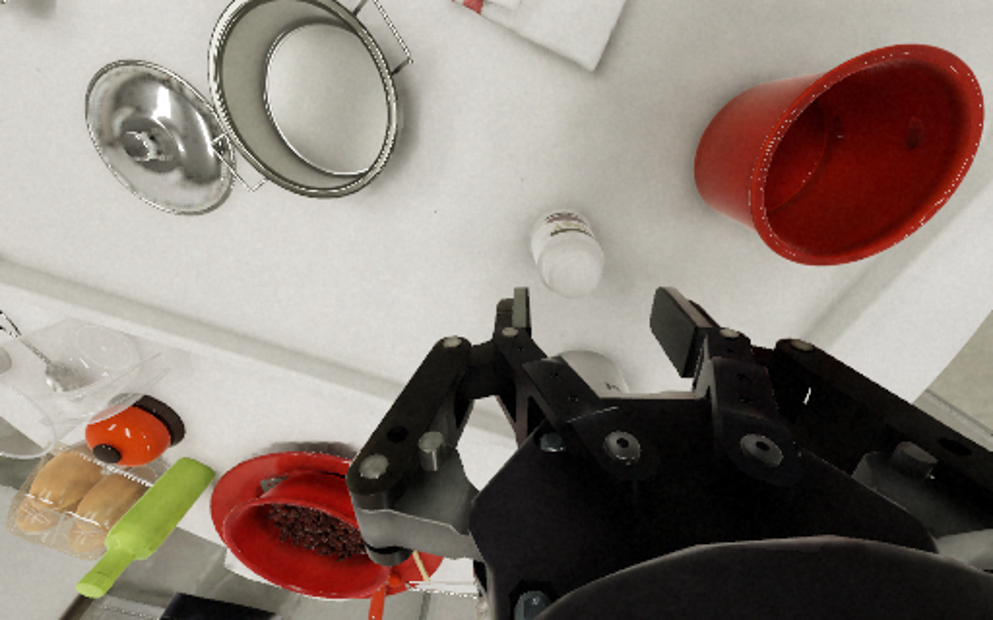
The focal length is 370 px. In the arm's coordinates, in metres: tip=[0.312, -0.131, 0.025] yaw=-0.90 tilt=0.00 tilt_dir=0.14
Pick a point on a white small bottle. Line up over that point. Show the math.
White small bottle: at (571, 239)
Where the gripper would land: (574, 273)
Offset right in the image: about 0.000 m
Offset up in the image: about 0.013 m
Image right, in the arm's axes = (cos(yaw), sin(yaw)) = (cos(-0.90), sin(-0.90)) = (0.622, -0.783)
Image up, in the arm's axes = (-sin(yaw), cos(yaw)) = (0.783, 0.622)
Move = offset right * image right + offset up * image up = 0.000 * (0.622, -0.783) + 0.013 * (0.783, 0.622) = (0.010, 0.008) m
New position = tip + move = (0.312, -0.131) + (0.010, 0.008) = (0.322, -0.123) m
Distance to move = sqrt(0.010^2 + 0.008^2) = 0.013 m
Lined up to begin with (within 0.02 m)? 0.013 < 0.02, so yes
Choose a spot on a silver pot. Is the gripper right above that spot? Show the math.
Silver pot: at (276, 55)
Where the gripper would land: (574, 273)
Offset right in the image: about -0.171 m
Offset up in the image: about 0.111 m
Image right, in the arm's axes = (cos(yaw), sin(yaw)) = (cos(-0.90), sin(-0.90)) = (0.622, -0.783)
Image up, in the arm's axes = (-sin(yaw), cos(yaw)) = (0.783, 0.622)
Move = offset right * image right + offset up * image up = -0.171 * (0.622, -0.783) + 0.111 * (0.783, 0.622) = (-0.019, 0.203) m
New position = tip + move = (0.312, -0.131) + (-0.019, 0.203) = (0.293, 0.072) m
Distance to move = sqrt((-0.019)^2 + 0.203^2) = 0.204 m
Lined up (within 0.02 m)? 0.204 >= 0.02, so no
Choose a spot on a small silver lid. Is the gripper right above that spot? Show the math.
Small silver lid: at (161, 142)
Where the gripper would land: (574, 273)
Offset right in the image: about -0.254 m
Offset up in the image: about 0.066 m
Image right, in the arm's axes = (cos(yaw), sin(yaw)) = (cos(-0.90), sin(-0.90)) = (0.622, -0.783)
Image up, in the arm's axes = (-sin(yaw), cos(yaw)) = (0.783, 0.622)
Move = offset right * image right + offset up * image up = -0.254 * (0.622, -0.783) + 0.066 * (0.783, 0.622) = (-0.106, 0.240) m
New position = tip + move = (0.312, -0.131) + (-0.106, 0.240) = (0.206, 0.109) m
Distance to move = sqrt((-0.106)^2 + 0.240^2) = 0.262 m
Lined up (within 0.02 m)? 0.262 >= 0.02, so no
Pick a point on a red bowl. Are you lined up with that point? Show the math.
Red bowl: at (315, 570)
Where the gripper would land: (574, 273)
Offset right in the image: about -0.250 m
Offset up in the image: about -0.362 m
Image right, in the arm's axes = (cos(yaw), sin(yaw)) = (cos(-0.90), sin(-0.90)) = (0.622, -0.783)
Image up, in the arm's axes = (-sin(yaw), cos(yaw)) = (0.783, 0.622)
Move = offset right * image right + offset up * image up = -0.250 * (0.622, -0.783) + (-0.362) * (0.783, 0.622) = (-0.439, -0.029) m
New position = tip + move = (0.312, -0.131) + (-0.439, -0.029) = (-0.127, -0.160) m
Distance to move = sqrt((-0.439)^2 + (-0.029)^2) = 0.440 m
Lined up (within 0.02 m)? 0.440 >= 0.02, so no
